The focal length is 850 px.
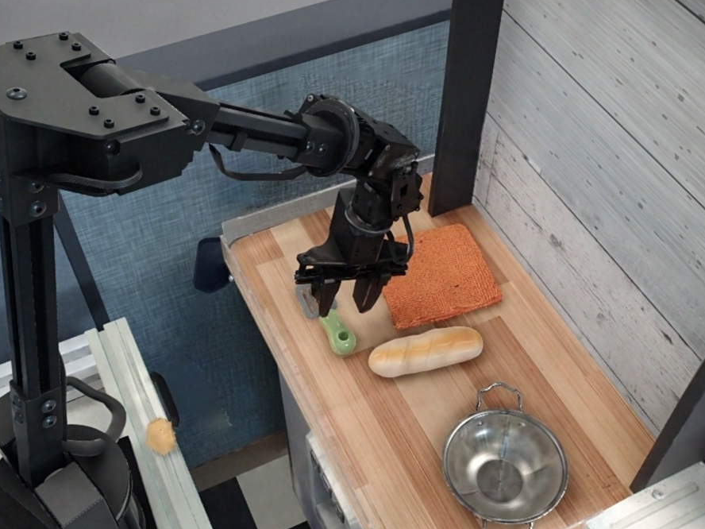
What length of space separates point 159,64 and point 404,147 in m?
0.256

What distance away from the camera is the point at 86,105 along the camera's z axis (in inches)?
15.02

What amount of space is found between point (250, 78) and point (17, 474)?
1.228ft

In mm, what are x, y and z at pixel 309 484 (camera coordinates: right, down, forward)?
(-53, 267, 1026)

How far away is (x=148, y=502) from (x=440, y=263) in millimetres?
341

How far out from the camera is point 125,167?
0.378 metres

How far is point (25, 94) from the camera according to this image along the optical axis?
1.235 feet

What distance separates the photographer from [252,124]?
48.5cm

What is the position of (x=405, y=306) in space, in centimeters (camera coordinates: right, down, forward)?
(4.8, 3.9, 77.8)

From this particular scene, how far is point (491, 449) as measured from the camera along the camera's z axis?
2.268 ft

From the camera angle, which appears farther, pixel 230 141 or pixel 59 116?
pixel 230 141

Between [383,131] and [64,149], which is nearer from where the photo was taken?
[64,149]

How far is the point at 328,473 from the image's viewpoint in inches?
32.04

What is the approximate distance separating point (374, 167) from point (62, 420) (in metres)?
0.264

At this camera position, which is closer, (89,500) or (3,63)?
(3,63)

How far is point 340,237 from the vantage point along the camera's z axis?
2.272 feet

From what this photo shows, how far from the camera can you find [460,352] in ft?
2.404
